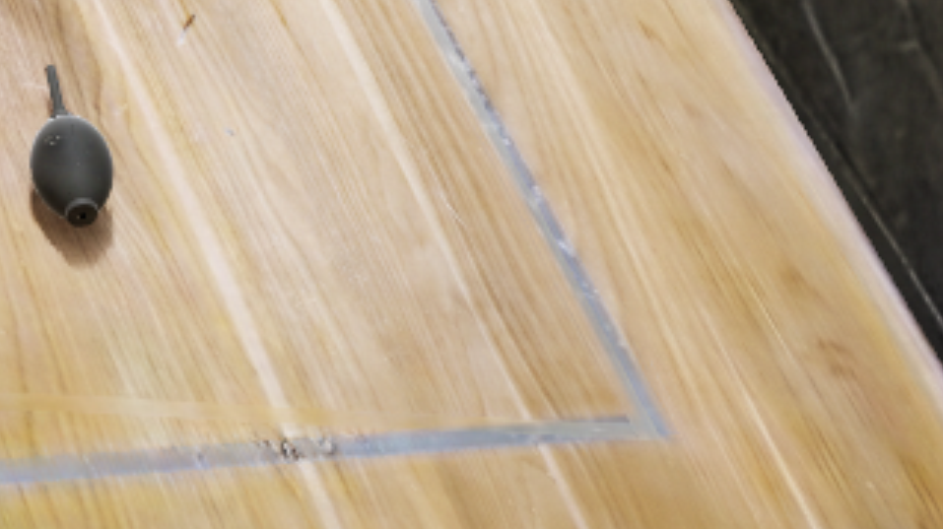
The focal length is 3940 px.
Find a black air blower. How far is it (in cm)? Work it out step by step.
Pixel: (63, 175)
Edge pixels: (30, 171), (95, 127)
Span in pixels = sqrt((95 - 30)^2 + (171 - 127)^2) = 78 px
True span: about 5.0 cm
Depth = focal length * true span / span in pixels = 3940 * 5.0 / 78 = 252.6 cm
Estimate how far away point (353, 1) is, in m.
2.787
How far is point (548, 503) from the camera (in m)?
2.485
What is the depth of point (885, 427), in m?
2.655
